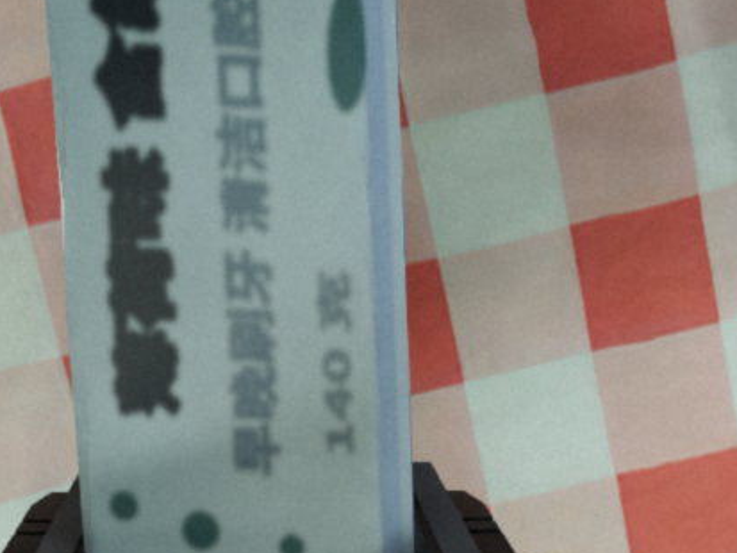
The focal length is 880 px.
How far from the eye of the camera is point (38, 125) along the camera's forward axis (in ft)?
0.801

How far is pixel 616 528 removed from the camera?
11.34 inches

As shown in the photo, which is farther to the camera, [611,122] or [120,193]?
[611,122]

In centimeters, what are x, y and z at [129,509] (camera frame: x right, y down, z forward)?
(-3.1, 3.0, 11.1)

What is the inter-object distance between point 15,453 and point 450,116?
164 mm

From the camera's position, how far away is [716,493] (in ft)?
0.952

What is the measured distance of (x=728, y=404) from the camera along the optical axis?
0.287m

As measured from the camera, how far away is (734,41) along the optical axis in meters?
0.276

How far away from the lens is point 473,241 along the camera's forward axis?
26.7cm

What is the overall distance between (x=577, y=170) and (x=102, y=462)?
193 mm

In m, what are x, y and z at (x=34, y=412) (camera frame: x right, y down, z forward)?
(-0.100, 0.041, 0.255)

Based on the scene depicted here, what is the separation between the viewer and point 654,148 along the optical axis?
0.888 feet

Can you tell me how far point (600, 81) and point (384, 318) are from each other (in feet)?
0.580

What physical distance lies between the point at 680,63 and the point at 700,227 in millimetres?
49

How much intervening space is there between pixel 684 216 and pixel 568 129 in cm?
4.4

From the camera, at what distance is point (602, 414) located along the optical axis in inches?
11.11

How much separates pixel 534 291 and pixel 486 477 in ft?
0.195

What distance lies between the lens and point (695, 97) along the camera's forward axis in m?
0.273

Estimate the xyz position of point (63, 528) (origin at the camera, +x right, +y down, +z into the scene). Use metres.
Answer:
(-0.042, 0.035, 0.118)

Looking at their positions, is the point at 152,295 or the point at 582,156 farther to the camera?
the point at 582,156
